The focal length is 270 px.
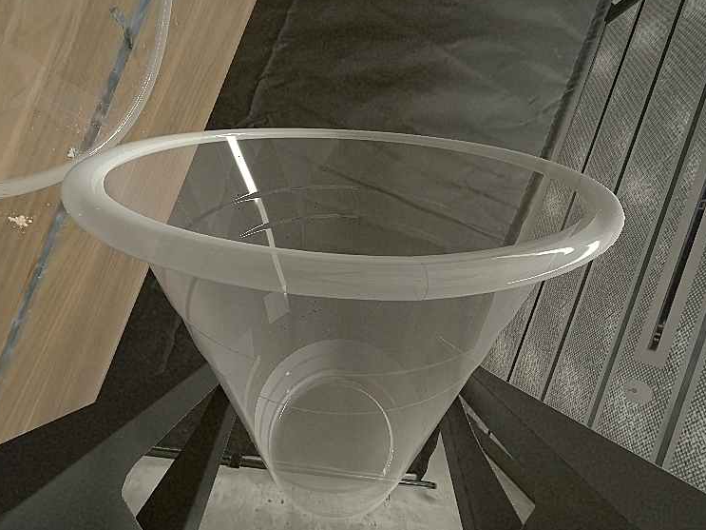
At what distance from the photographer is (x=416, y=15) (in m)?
0.662

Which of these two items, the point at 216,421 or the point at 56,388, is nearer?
the point at 216,421

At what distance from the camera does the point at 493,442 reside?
137.9cm

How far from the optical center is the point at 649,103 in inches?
49.14

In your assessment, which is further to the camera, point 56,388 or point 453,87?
point 453,87

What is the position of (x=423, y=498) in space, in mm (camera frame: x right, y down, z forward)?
(245, 811, 939)

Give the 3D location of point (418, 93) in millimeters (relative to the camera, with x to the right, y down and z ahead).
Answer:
(168, -441, 682)

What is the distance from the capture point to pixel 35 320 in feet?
1.163

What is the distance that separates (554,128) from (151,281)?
1140 millimetres

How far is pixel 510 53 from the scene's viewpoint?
2.340ft

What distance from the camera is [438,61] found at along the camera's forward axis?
680mm

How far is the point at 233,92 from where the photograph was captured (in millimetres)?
601

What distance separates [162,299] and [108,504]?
27.55 inches

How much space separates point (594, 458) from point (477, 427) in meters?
1.816

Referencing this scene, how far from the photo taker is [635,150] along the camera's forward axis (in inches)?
48.55

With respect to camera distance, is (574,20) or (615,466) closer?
(615,466)

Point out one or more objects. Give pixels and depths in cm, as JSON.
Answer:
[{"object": "clear cup", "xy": [378, 323], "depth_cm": 2.8}]

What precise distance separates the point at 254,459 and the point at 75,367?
0.475 m
